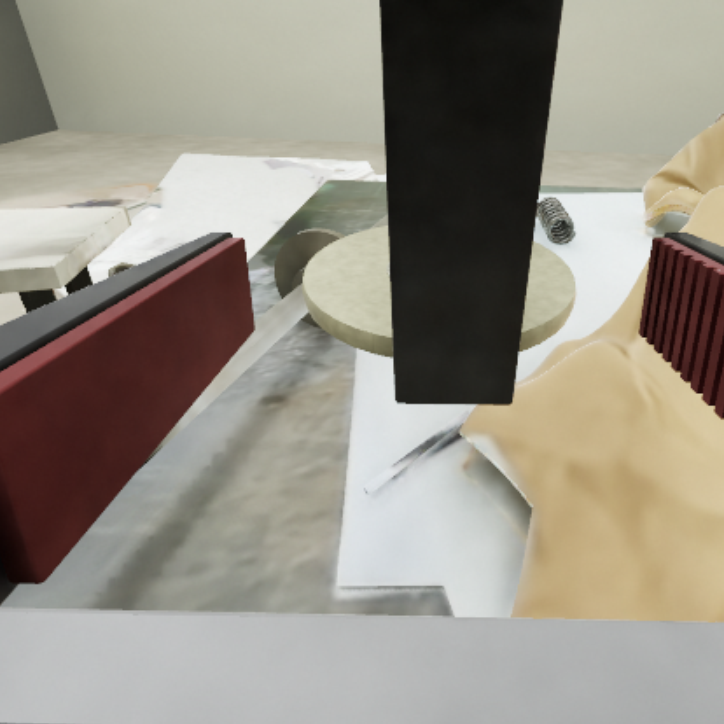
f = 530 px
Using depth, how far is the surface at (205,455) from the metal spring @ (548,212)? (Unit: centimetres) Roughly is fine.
About 33 centimetres
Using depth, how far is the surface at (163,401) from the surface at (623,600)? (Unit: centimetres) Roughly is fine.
About 16 centimetres
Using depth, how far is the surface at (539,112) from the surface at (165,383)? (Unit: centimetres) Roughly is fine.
About 7 centimetres
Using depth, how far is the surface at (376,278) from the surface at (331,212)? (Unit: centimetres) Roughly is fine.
About 42 centimetres
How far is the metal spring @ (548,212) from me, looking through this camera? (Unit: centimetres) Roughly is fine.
About 43 centimetres
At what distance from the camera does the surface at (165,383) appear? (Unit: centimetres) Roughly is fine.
About 8 centimetres
